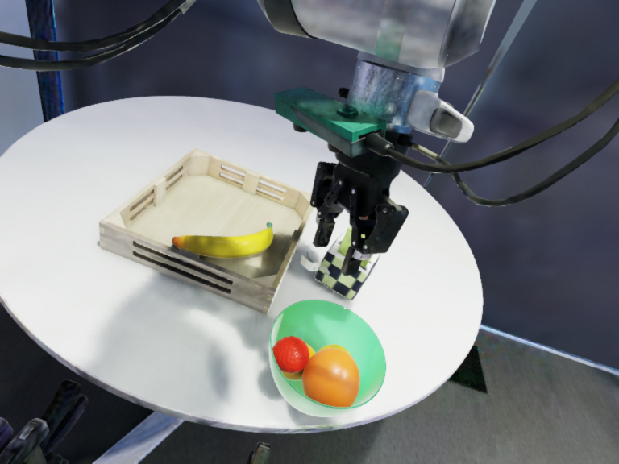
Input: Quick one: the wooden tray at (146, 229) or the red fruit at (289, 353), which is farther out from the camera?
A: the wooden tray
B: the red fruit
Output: A
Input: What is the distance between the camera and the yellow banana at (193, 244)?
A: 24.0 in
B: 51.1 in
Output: A
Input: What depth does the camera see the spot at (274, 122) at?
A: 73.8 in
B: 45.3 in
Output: B
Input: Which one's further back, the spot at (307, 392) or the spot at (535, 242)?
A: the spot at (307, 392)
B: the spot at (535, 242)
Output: B
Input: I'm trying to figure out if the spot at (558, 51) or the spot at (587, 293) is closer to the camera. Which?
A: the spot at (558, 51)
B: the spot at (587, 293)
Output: A
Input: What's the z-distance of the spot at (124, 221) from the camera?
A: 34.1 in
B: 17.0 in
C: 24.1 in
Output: C
